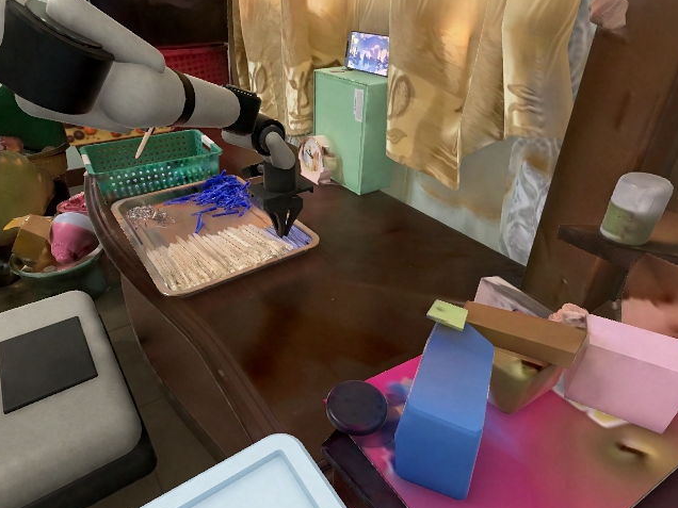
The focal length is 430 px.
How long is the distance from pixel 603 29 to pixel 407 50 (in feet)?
1.195

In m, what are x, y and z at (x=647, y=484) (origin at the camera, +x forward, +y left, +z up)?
(0.365, -0.247, -0.185)

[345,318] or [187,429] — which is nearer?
[345,318]

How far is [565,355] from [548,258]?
0.255 meters

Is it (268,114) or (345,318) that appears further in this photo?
(268,114)

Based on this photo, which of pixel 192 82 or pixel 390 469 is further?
pixel 192 82

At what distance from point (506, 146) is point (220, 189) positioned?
1.942ft

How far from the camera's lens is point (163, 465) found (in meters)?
0.851

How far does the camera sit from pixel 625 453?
38.7 cm

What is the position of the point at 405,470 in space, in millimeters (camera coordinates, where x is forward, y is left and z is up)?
(347, -52, -171)

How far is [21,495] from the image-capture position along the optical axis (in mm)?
629

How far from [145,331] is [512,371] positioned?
921mm

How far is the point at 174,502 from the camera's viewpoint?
27.9 cm

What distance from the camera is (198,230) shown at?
0.835m

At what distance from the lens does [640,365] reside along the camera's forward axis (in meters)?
0.383

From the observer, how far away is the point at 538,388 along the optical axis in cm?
41.7

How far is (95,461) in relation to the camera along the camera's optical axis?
68.5 centimetres
